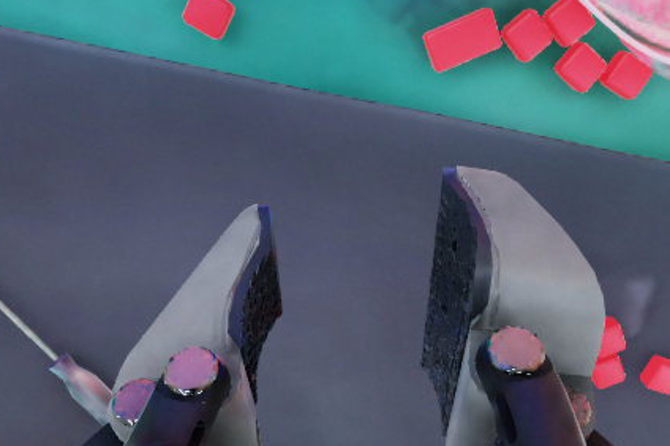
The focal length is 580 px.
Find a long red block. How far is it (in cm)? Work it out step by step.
Position in the image: (449, 40)
Opposite edges: (428, 54), (496, 25)
Size in the image = √((496 - 428)² + (54 - 25)²) = 74 px
Real size ≈ 2.1 cm
Distance from the camera = focal length · real size / size in the image = 580 · 2.1 / 74 = 16.5 cm
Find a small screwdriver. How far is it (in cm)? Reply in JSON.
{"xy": [94, 386], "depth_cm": 21.4}
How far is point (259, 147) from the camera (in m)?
0.188
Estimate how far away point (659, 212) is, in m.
0.201
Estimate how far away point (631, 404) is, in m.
0.231
